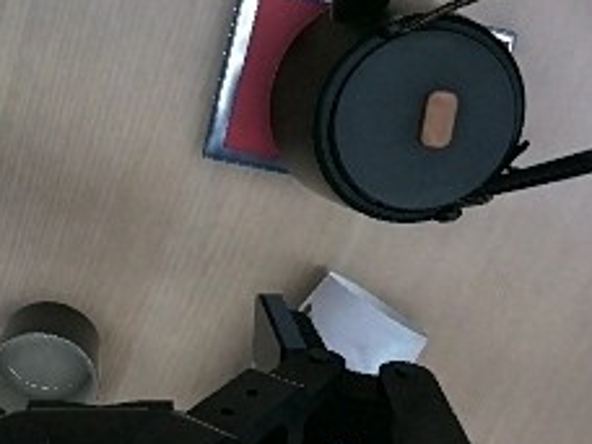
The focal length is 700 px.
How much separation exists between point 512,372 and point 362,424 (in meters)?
0.268

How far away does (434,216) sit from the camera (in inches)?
11.55

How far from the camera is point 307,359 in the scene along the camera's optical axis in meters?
0.167

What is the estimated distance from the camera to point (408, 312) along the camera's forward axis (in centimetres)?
38.8

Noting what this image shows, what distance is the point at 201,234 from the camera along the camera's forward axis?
35.0cm

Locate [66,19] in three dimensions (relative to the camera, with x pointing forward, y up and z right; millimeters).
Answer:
(305, 92, -104)

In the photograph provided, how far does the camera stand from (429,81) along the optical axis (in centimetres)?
27.1

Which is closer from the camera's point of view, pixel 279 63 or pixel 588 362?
pixel 279 63

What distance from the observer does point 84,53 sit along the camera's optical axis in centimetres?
31.1

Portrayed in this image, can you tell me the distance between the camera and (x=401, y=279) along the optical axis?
0.381 m

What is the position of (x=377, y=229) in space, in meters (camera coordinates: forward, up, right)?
(0.369, -0.004, 0.037)

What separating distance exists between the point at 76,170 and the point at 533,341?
257 millimetres

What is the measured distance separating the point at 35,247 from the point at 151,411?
219 mm

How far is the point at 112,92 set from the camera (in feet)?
1.048

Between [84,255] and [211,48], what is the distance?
4.67 inches
